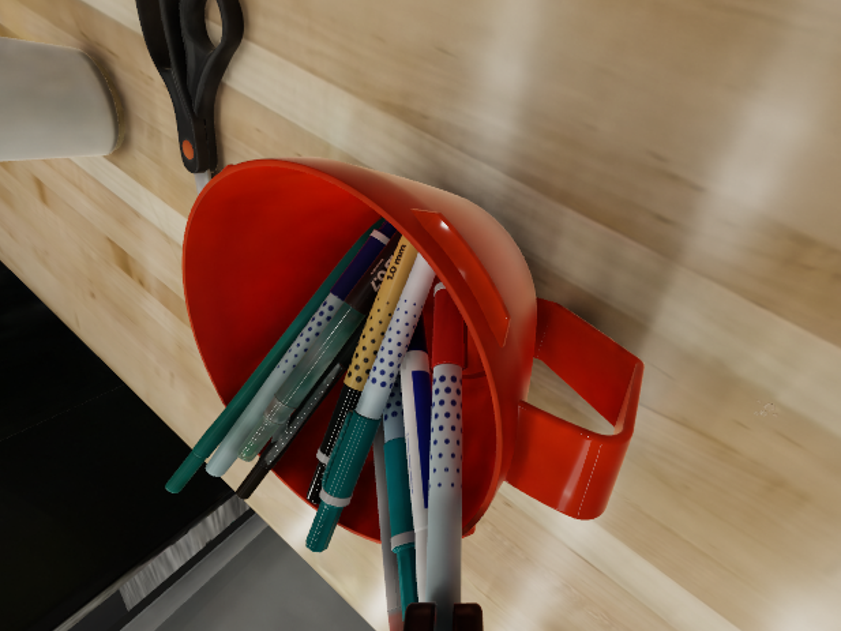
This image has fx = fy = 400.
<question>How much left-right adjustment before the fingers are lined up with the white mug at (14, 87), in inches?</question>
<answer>left by 10.0 inches</answer>
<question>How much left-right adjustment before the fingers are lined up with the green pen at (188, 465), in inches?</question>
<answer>left by 4.1 inches</answer>
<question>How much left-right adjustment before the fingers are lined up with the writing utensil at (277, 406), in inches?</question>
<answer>left by 2.7 inches</answer>
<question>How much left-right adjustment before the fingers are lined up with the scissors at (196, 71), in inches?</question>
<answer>left by 5.5 inches</answer>
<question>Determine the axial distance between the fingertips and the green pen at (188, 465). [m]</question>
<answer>~0.061 meters</answer>
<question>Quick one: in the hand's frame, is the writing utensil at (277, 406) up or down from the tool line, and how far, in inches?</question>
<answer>up by 1.0 inches</answer>
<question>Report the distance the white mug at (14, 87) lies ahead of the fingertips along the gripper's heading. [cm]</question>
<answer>~17.2 centimeters</answer>
